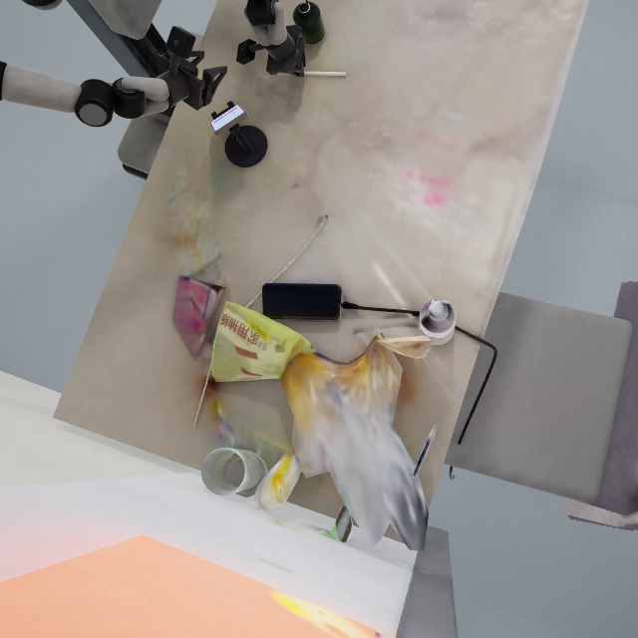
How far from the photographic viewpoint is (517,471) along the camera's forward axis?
1.773 metres

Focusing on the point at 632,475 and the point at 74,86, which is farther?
the point at 632,475

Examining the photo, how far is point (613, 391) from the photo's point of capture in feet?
5.804

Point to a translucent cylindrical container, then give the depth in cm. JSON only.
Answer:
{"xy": [215, 470], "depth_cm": 151.8}

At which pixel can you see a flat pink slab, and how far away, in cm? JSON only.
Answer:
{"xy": [196, 296], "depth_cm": 165.1}

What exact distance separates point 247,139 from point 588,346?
0.921 m

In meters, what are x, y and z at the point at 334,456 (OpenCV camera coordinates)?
(0.029, 0.261, 1.459)

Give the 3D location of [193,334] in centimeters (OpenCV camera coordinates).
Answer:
(-26.8, 3.3, 163.7)

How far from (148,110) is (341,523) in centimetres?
82.9

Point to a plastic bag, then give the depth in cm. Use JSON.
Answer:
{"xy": [348, 428], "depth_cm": 146.2}

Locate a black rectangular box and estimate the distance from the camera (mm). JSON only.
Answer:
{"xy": [316, 307], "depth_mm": 1585}

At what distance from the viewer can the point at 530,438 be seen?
1.780 meters

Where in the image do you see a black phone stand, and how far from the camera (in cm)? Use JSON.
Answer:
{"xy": [237, 146], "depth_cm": 170.1}

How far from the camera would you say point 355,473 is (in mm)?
1444

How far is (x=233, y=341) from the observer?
5.103ft

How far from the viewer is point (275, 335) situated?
1.546 metres

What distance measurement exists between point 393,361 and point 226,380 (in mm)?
368

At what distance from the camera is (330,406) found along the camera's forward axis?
58.23 inches

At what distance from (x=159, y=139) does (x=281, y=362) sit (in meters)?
1.121

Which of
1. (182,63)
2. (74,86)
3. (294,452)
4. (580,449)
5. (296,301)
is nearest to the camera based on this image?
(74,86)

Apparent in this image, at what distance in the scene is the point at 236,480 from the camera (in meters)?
1.573

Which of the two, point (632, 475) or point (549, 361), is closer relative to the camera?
point (632, 475)

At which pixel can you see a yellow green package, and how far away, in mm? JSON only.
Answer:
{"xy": [250, 350], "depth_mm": 1548}
